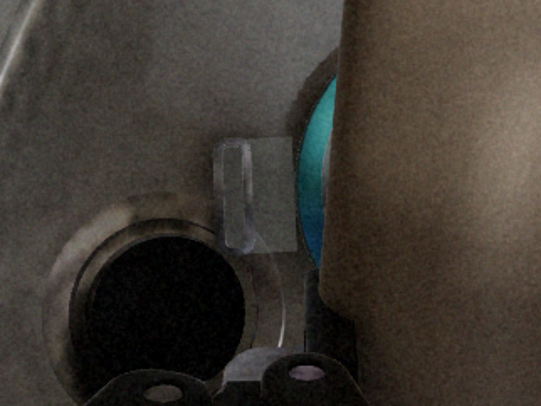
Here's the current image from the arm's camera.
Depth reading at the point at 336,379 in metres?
0.119

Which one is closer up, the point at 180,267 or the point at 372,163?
point at 372,163

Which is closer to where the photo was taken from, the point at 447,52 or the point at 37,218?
point at 447,52

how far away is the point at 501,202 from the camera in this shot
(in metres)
0.141

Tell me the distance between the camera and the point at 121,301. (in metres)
0.424

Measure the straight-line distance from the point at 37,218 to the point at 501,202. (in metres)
0.304

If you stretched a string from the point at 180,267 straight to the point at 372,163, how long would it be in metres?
0.286

